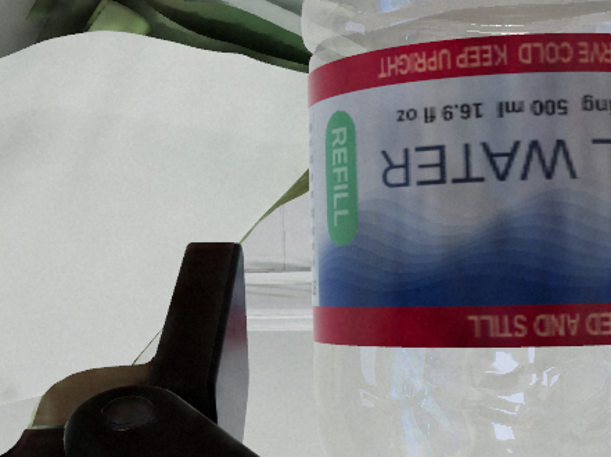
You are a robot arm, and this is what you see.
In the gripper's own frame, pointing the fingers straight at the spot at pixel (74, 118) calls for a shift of 129 mm to the left and 78 mm down.
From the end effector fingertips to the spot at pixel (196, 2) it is 329 mm.
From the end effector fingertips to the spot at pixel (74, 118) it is 317 mm.
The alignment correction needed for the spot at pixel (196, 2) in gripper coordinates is 85 mm to the left and 42 mm down.
